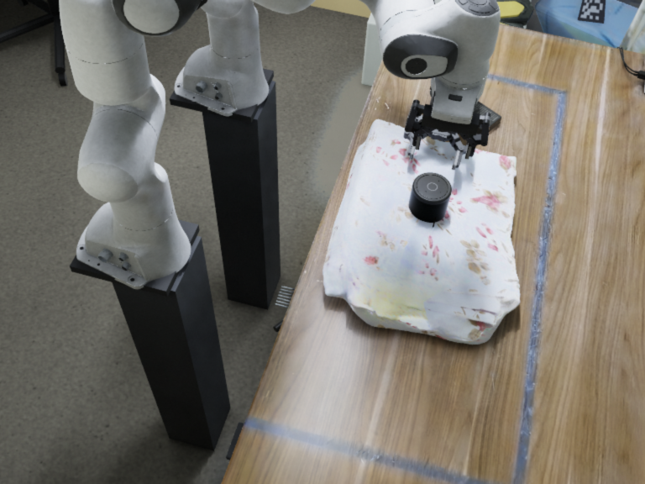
Is pixel (x=258, y=217) in front of pixel (x=537, y=325), as seen from the camera?
(1) Yes
(2) No
Answer:
2
Which one is closer up, pixel (x=28, y=401) or the black speaker at (x=428, y=203)?
(1) pixel (x=28, y=401)
(2) the black speaker at (x=428, y=203)
Answer:
2
How far into the scene is pixel (x=556, y=316), counting from the camera?
(1) 143 centimetres
(2) 68 centimetres
Answer:
1
